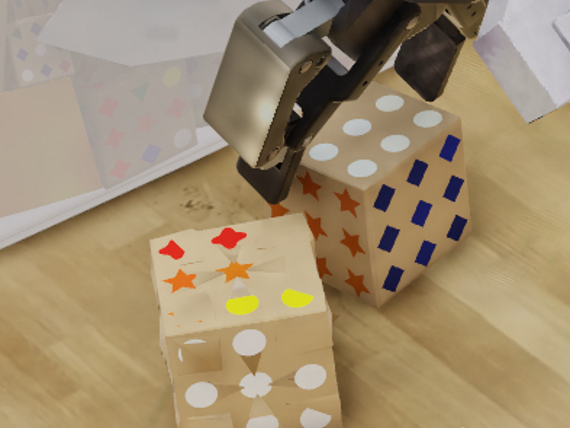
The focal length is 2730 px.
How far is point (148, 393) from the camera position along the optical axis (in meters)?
0.99

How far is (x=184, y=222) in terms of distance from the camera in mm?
1066

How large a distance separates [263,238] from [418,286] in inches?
3.35

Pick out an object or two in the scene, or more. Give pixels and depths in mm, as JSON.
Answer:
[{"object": "wooden cube", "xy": [255, 321], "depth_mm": 923}]

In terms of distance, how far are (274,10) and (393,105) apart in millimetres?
126

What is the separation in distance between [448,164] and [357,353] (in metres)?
0.08

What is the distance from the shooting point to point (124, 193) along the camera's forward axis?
3.564ft

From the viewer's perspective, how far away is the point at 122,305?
1.03 meters

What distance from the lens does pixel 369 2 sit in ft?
2.96

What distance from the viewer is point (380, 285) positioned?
1003 millimetres

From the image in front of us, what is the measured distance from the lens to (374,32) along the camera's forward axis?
92.6 cm

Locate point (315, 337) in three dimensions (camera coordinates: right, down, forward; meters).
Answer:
(0.010, 0.042, 0.929)

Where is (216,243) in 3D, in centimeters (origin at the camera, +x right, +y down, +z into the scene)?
(-2.4, 1.0, 95.8)

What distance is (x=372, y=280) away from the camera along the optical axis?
100.1cm

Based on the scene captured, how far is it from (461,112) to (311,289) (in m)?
0.20

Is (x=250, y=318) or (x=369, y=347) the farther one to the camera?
(x=369, y=347)
